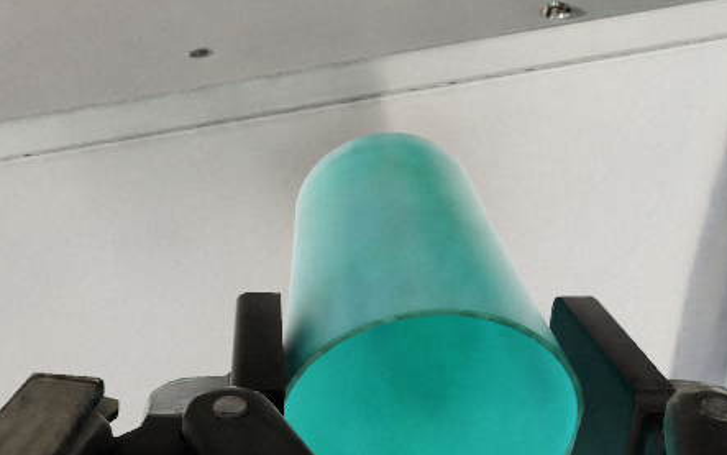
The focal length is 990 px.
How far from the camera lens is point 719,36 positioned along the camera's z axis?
24.0 cm

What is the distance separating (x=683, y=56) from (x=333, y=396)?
11.8cm

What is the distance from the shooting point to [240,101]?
22.5 cm

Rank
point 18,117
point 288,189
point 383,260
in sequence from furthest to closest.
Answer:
point 288,189 > point 18,117 > point 383,260

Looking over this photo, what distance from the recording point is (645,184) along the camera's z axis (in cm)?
25.7

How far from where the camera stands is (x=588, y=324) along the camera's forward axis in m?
0.158

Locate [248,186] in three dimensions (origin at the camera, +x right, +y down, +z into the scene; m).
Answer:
(-0.028, -0.010, 0.238)

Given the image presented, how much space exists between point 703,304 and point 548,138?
0.235ft

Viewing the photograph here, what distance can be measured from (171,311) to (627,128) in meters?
0.121

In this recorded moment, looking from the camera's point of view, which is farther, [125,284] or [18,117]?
[125,284]

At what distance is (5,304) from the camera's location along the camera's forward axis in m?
0.243

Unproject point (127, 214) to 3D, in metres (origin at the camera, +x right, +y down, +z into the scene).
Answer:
(-0.057, -0.003, 0.236)

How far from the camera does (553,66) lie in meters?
0.237

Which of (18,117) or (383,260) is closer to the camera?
(383,260)

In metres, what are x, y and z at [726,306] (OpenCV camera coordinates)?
(0.097, 0.022, 0.281)

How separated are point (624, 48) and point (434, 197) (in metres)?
0.080

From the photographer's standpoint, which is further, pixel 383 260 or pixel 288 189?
pixel 288 189

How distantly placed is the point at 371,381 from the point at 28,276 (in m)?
0.098

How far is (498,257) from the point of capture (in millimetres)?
168

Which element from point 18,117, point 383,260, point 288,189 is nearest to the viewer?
point 383,260

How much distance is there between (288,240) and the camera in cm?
24.8

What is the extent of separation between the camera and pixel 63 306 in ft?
0.808
